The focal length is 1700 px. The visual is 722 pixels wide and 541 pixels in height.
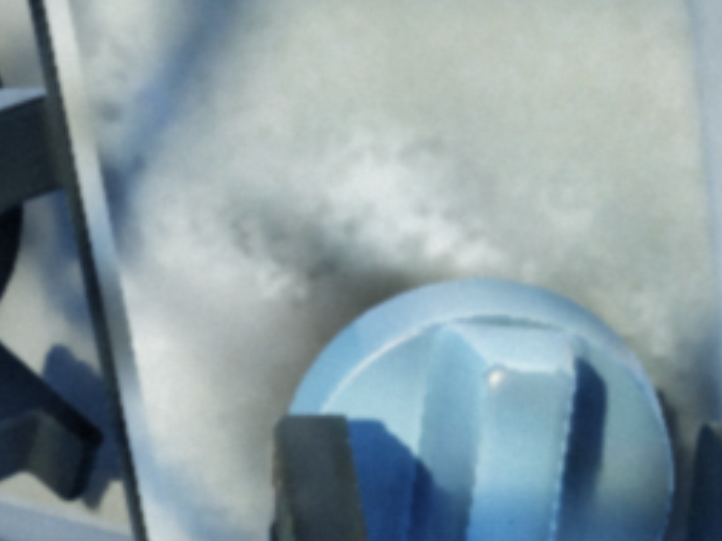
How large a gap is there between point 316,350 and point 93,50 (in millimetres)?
40

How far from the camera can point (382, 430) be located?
17.6 centimetres

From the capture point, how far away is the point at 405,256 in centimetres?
17.9

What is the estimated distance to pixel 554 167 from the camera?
178 mm

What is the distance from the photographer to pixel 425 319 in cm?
17.4

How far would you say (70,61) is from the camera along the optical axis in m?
0.174

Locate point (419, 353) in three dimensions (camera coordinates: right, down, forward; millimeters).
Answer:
(6, 8, 174)

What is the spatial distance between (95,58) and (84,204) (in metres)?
0.017

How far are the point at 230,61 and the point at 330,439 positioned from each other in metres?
0.040

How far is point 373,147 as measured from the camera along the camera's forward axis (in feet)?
0.575

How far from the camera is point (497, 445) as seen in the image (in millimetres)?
163

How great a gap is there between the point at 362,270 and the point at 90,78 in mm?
35

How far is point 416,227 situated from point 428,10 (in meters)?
0.023

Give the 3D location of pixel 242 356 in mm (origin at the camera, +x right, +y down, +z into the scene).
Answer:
(-13, 9, 181)

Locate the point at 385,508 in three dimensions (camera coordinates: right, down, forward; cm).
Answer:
(0.2, 2.5, 17.8)

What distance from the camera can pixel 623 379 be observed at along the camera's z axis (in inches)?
6.94

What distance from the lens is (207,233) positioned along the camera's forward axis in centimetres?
17.7
